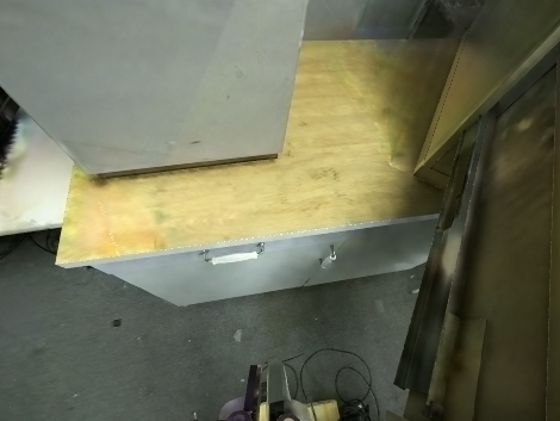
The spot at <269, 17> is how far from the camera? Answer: ~11.6 inches
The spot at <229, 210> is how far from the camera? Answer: ~19.9 inches
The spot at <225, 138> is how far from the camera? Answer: ~17.8 inches
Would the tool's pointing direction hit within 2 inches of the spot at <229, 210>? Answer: nope
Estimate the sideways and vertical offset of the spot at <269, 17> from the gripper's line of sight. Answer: right: 0.0 inches; up: 13.4 inches
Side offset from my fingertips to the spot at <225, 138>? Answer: left: 3.2 inches
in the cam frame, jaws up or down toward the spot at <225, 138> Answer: up
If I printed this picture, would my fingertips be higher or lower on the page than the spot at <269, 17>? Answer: lower
